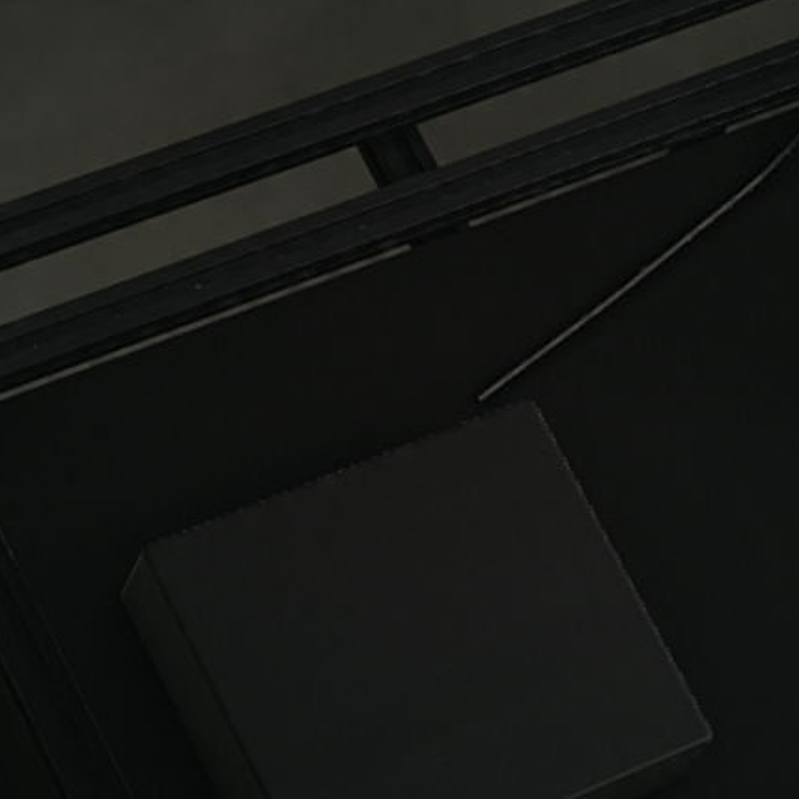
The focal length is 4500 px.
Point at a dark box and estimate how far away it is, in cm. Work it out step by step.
Location: (402, 575)
Edges: (194, 748), (629, 579)
Size in pixels = sqrt((629 - 194)^2 + (748 - 579)^2) = 467 px
Physical size: about 27.0 cm
Distance = focal length * physical size / size in pixels = 4500 * 27.0 / 467 = 260.2 cm
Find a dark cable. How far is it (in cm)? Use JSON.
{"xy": [719, 210], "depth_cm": 280.7}
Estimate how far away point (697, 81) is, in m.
2.825
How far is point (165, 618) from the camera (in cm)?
253.6
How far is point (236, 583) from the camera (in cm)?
253.9
